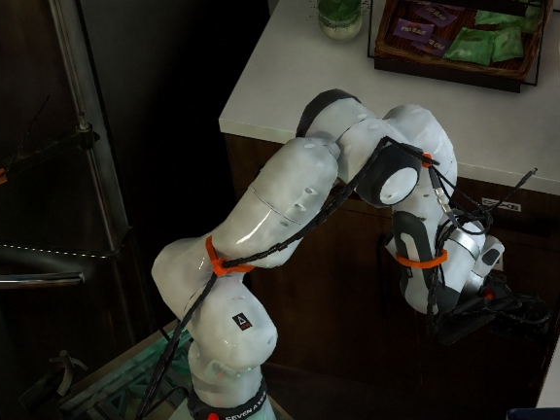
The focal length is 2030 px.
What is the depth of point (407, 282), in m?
3.333
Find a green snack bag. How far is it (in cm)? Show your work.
Pixel: (467, 46)
Edges: (453, 42), (491, 48)
Span in the image = √((491 − 453)² + (48 − 42)²) = 38 px
Real span ≈ 7.5 cm
Depth = focal length × real span ÷ span in the image = 2030 × 7.5 ÷ 38 = 400.7 cm
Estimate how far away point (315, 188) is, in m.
2.999
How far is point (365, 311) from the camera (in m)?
4.124
